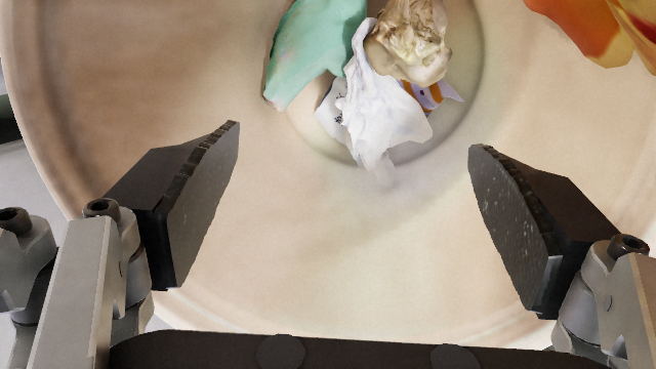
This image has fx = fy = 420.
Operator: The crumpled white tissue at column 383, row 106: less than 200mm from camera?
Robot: No.
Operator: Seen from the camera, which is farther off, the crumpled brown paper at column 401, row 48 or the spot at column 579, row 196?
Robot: The crumpled brown paper at column 401, row 48.
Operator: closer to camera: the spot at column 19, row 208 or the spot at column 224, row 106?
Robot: The spot at column 19, row 208.
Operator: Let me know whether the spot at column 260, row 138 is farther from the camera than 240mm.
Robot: Yes.
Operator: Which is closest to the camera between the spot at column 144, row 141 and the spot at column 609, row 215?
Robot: The spot at column 609, row 215.
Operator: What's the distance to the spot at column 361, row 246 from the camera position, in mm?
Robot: 292mm.
